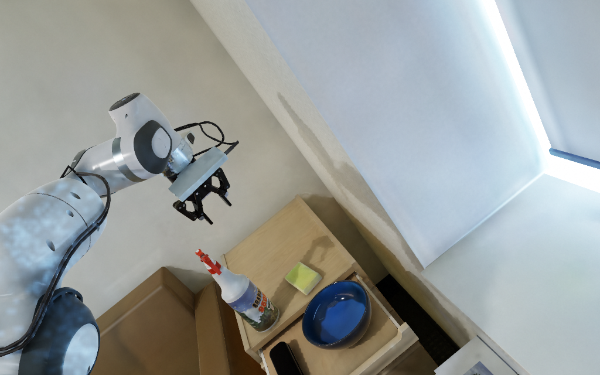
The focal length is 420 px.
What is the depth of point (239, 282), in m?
1.098
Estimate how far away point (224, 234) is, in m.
1.634
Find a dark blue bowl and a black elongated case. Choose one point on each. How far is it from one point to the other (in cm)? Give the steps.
Dark blue bowl: pixel (333, 306), depth ≈ 110.0 cm
Black elongated case: pixel (278, 355), depth ≈ 106.7 cm
Difference across the image ≈ 18.6 cm
Depth difference = 110.0 − 106.7 = 3.3 cm
Straight-line distance = √(difference across the image² + depth difference²) = √(18.6² + 3.3²) = 18.9 cm
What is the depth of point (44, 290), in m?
0.487
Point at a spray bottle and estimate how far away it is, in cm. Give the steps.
Position in the image: (262, 312)
Edge pixels: (233, 309), (256, 286)
Size in pixels = √((256 − 233)² + (309 − 286)²) = 33 px
True size ≈ 8.4 cm
Distance = focal length × true size / size in pixels = 420 × 8.4 / 33 = 106.9 cm
